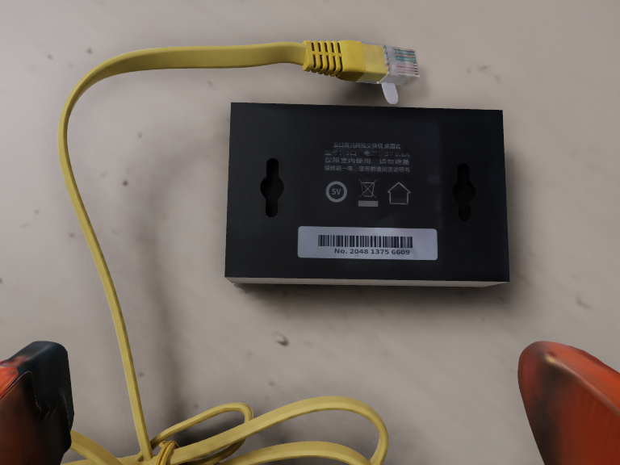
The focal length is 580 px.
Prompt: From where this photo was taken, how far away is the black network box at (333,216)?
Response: 16.9 cm

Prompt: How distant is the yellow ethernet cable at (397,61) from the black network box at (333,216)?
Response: 6.0 cm

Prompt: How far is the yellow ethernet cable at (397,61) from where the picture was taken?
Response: 19.1 cm

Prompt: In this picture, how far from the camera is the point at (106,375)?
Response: 18.1 cm

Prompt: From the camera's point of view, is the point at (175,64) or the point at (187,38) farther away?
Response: the point at (187,38)

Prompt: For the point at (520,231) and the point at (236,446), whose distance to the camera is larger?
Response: the point at (520,231)

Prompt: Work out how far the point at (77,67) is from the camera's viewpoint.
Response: 19.7 cm

